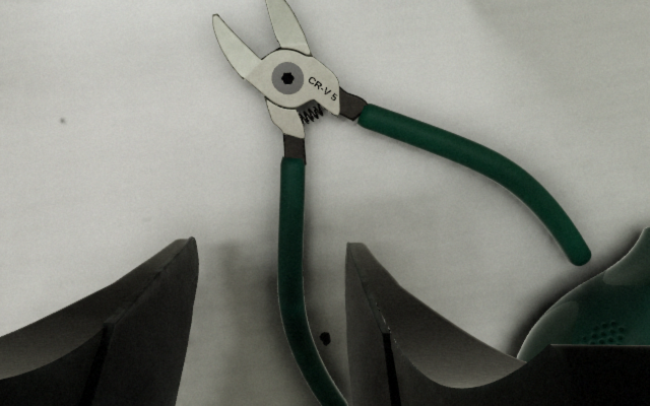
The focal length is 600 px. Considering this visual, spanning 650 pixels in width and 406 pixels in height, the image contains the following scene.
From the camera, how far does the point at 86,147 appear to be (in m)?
0.167

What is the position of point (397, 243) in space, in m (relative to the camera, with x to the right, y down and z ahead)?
(0.021, 0.012, 0.176)

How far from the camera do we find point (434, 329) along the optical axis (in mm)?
88

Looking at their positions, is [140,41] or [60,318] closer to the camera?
[60,318]

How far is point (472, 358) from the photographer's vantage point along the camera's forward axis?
0.248 feet

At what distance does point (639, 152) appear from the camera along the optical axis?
17.5 centimetres

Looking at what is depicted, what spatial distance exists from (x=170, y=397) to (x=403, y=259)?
80 millimetres

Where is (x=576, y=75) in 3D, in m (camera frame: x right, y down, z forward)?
(0.072, -0.036, 0.171)

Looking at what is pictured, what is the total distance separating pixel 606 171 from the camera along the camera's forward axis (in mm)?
176

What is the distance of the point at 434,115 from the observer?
0.559 feet

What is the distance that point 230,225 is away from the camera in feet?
0.567

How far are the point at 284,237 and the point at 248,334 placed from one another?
0.114 feet

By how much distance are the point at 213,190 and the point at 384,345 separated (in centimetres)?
9.7

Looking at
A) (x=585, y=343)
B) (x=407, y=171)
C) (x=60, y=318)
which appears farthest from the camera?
(x=407, y=171)

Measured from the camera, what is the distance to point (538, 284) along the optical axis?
0.594 feet

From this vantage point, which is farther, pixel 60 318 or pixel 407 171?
pixel 407 171

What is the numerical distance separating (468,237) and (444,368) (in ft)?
0.363
